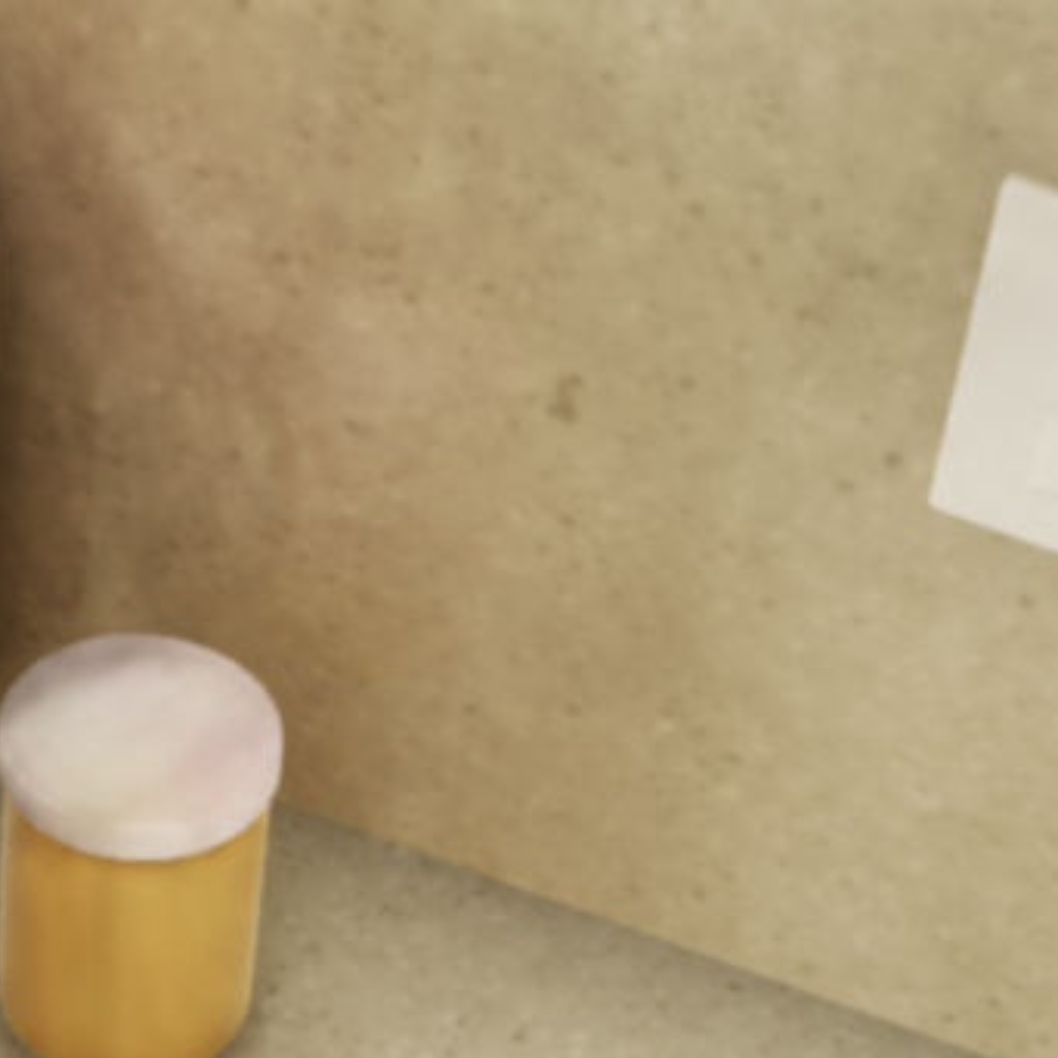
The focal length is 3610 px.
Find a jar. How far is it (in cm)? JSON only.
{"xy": [125, 855], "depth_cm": 86.0}
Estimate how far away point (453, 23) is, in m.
0.826
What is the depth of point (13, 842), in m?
0.886
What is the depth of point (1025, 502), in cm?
83.7
